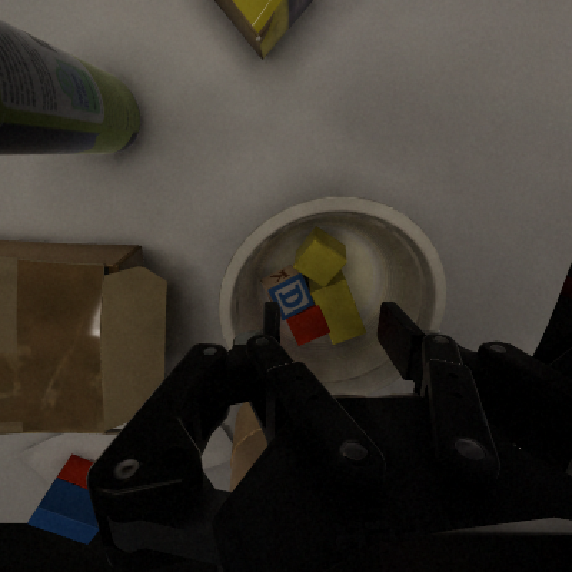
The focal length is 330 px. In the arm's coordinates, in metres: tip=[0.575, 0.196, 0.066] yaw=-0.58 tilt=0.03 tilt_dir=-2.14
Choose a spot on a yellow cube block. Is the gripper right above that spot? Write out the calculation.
Yellow cube block: at (319, 248)
Going straight down, the gripper lands at: (311, 268)
Gap right in the picture ~ 0.004 m
Gap up in the picture ~ 0.017 m
Picture right, in the arm's axes = (cos(yaw), sin(yaw)) = (cos(-0.58), sin(-0.58)) = (0.836, -0.548)
Picture up, in the arm's axes = (-sin(yaw), cos(yaw)) = (0.548, 0.836)
Move = gap right * picture right + gap up * picture up = 0.004 * (0.836, -0.548) + 0.017 * (0.548, 0.836) = (0.013, 0.012) m
New position = tip + move = (0.575, 0.196) + (0.013, 0.012) = (0.588, 0.208) m
Distance to move = sqrt(0.013**2 + 0.012**2) = 0.018 m
Lined up (within 0.02 m)? 0.018 < 0.02, so yes
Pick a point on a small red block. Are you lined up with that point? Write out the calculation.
Small red block: at (311, 322)
Going straight down, the gripper lands at: (311, 268)
Gap right in the picture ~ 0.002 m
Gap up in the picture ~ -0.044 m
Picture right, in the arm's axes = (cos(yaw), sin(yaw)) = (cos(-0.58), sin(-0.58)) = (0.836, -0.548)
Picture up, in the arm's axes = (-sin(yaw), cos(yaw)) = (0.548, 0.836)
Move = gap right * picture right + gap up * picture up = 0.002 * (0.836, -0.548) + (-0.044) * (0.548, 0.836) = (-0.022, -0.038) m
New position = tip + move = (0.575, 0.196) + (-0.022, -0.038) = (0.553, 0.158) m
Distance to move = sqrt((-0.022)**2 + (-0.038)**2) = 0.044 m
Lined up (within 0.02 m)? 0.044 >= 0.02, so no
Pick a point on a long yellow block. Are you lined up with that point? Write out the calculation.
Long yellow block: at (345, 329)
Going straight down, the gripper lands at: (311, 268)
Gap right in the picture ~ 0.030 m
Gap up in the picture ~ -0.051 m
Picture right, in the arm's axes = (cos(yaw), sin(yaw)) = (cos(-0.58), sin(-0.58)) = (0.836, -0.548)
Picture up, in the arm's axes = (-sin(yaw), cos(yaw)) = (0.548, 0.836)
Move = gap right * picture right + gap up * picture up = 0.030 * (0.836, -0.548) + (-0.051) * (0.548, 0.836) = (-0.003, -0.059) m
New position = tip + move = (0.575, 0.196) + (-0.003, -0.059) = (0.572, 0.137) m
Distance to move = sqrt((-0.003)**2 + (-0.059)**2) = 0.059 m
Lined up (within 0.02 m)? 0.059 >= 0.02, so no
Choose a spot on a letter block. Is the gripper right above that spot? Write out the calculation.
Letter block: at (283, 280)
Going straight down, the gripper lands at: (311, 268)
Gap right in the picture ~ -0.019 m
Gap up in the picture ~ -0.010 m
Picture right, in the arm's axes = (cos(yaw), sin(yaw)) = (cos(-0.58), sin(-0.58)) = (0.836, -0.548)
Picture up, in the arm's axes = (-sin(yaw), cos(yaw)) = (0.548, 0.836)
Move = gap right * picture right + gap up * picture up = -0.019 * (0.836, -0.548) + (-0.010) * (0.548, 0.836) = (-0.021, 0.002) m
New position = tip + move = (0.575, 0.196) + (-0.021, 0.002) = (0.554, 0.198) m
Distance to move = sqrt((-0.021)**2 + 0.002**2) = 0.021 m
Lined up (within 0.02 m)? 0.021 >= 0.02, so no
